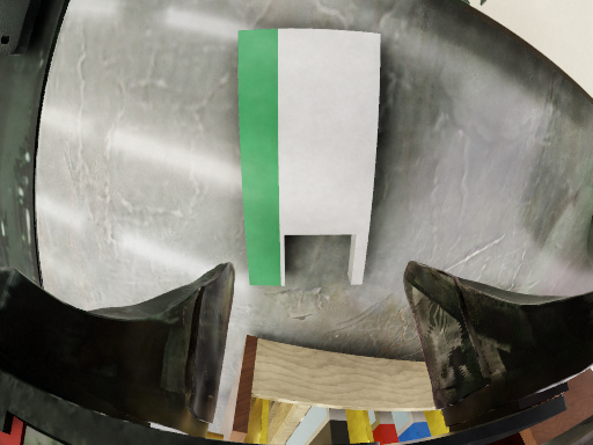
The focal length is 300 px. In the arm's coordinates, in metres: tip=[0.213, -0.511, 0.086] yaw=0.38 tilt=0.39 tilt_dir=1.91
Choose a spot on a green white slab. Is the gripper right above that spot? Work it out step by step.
Green white slab: at (308, 138)
Going straight down, the gripper lands at: (318, 228)
Offset right in the image ≈ -0.006 m
Offset up in the image ≈ 0.048 m
Image right, in the arm's axes = (cos(yaw), sin(yaw)) = (cos(0.38), sin(0.38)) = (0.929, 0.371)
Image up, in the arm's axes = (-sin(yaw), cos(yaw)) = (-0.371, 0.929)
Move = offset right × image right + offset up × image up = -0.006 × (0.929, 0.371) + 0.048 × (-0.371, 0.929) = (-0.023, 0.042) m
Target = tip + move = (0.213, -0.511) + (-0.023, 0.042) = (0.190, -0.469) m
Distance to move = √((-0.023)² + 0.042²) = 0.048 m
Lined up (within 0.02 m)? 0.048 ≥ 0.02, so no
